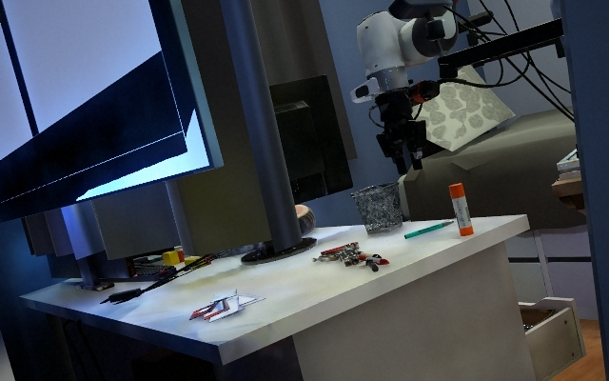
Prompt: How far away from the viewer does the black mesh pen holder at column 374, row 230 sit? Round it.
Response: about 1.6 meters

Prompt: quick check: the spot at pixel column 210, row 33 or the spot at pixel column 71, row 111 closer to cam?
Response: the spot at pixel column 210, row 33

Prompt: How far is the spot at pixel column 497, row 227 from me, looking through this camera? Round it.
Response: about 1.3 meters

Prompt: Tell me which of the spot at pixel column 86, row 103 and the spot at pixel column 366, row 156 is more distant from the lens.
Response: the spot at pixel column 366, row 156

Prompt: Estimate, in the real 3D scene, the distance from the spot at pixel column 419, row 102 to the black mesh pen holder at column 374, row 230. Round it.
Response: about 0.3 meters

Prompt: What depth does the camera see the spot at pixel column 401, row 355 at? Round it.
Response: about 1.3 meters

